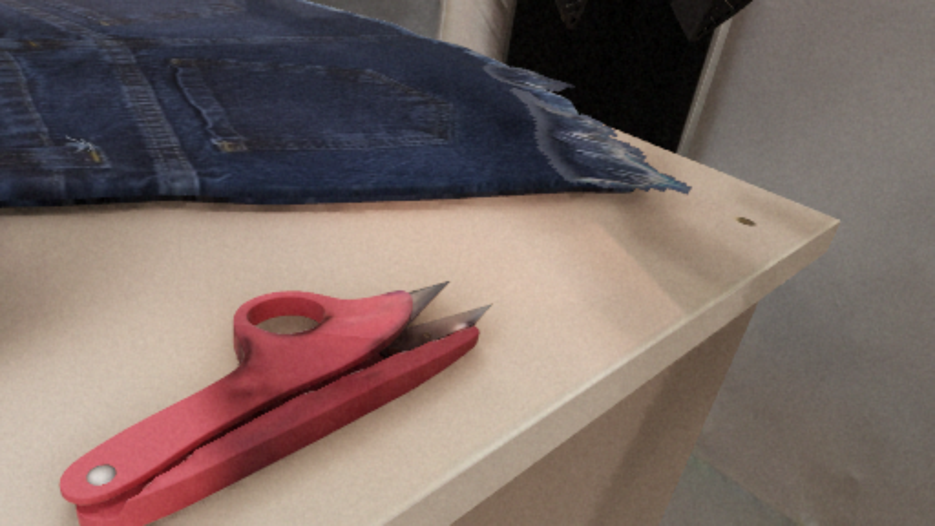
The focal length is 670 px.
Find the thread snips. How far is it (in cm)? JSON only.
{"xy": [232, 444], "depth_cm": 13.2}
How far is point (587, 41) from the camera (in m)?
0.65
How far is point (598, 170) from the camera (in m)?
0.30
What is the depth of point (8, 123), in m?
0.24
